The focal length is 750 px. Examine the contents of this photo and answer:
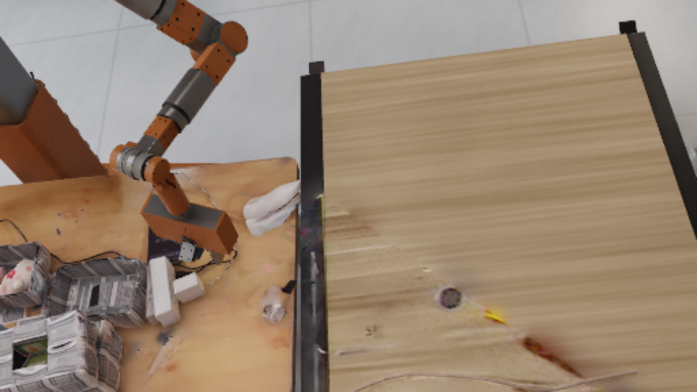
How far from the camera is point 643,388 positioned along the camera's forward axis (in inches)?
51.27

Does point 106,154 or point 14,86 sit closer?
point 14,86

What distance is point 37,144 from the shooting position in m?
1.745

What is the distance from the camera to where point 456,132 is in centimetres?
165.8

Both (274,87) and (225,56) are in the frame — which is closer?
(225,56)

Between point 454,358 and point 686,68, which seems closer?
point 454,358

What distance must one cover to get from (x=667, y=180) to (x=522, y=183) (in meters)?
0.286

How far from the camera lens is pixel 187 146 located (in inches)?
108.87

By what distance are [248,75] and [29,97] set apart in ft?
4.149

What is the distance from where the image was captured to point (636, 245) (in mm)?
1448

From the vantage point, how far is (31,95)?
1.728m

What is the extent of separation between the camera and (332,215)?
159.0cm

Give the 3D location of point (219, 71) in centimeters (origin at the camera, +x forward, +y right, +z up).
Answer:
(135.1, -23.1, 22.4)

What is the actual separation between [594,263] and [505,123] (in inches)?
14.92

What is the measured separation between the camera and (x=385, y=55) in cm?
286.0

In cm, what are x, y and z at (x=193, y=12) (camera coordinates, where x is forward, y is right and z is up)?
(137.3, -28.2, 33.4)

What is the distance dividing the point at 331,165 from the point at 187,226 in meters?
0.423
